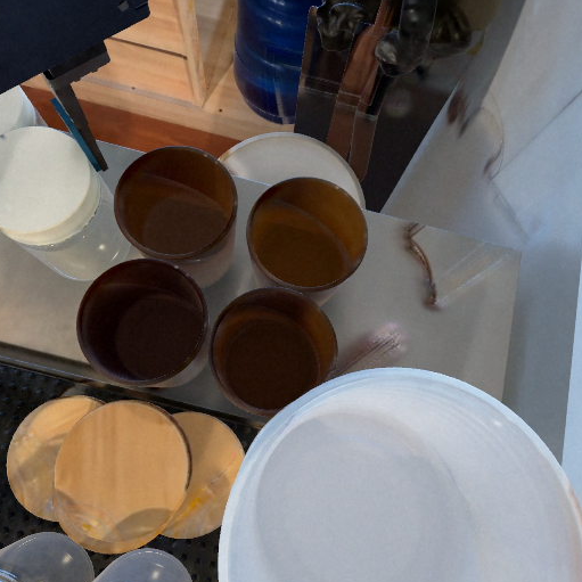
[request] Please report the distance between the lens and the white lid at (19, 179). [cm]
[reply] 26
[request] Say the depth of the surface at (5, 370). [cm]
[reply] 33
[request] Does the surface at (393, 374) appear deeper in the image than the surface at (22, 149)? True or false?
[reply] false
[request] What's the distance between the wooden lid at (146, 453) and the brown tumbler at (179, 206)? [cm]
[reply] 17
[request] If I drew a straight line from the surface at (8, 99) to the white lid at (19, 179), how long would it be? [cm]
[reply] 6
